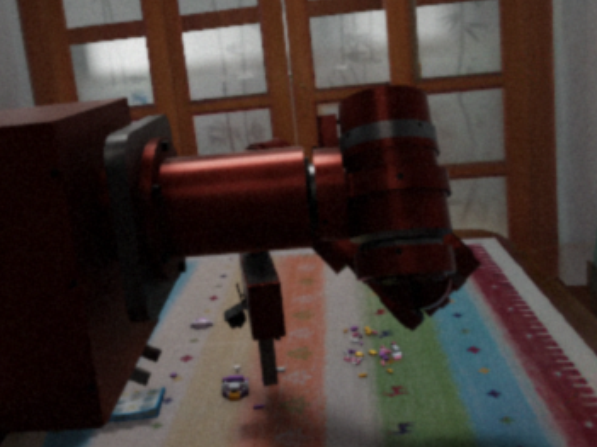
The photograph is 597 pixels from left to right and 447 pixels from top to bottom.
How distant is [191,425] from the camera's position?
85.7 cm

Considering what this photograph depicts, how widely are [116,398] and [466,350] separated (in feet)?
2.20

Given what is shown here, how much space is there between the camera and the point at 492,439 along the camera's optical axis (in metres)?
0.79

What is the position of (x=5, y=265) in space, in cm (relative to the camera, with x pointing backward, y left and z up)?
(-39.5, 20.4, -2.7)

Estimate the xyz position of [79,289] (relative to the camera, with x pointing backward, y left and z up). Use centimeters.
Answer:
(-40.0, 15.4, -4.3)

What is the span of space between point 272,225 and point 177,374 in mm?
629

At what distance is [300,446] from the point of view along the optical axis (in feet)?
2.64

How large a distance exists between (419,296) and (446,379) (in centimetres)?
40.5

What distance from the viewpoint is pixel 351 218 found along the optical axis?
0.45m

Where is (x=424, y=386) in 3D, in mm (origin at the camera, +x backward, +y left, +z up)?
(-907, -179, -230)

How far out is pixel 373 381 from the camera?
928mm

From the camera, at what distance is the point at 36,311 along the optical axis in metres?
0.41

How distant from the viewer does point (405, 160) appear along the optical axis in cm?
43.2

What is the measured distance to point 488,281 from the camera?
4.026ft

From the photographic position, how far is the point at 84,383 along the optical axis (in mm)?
423
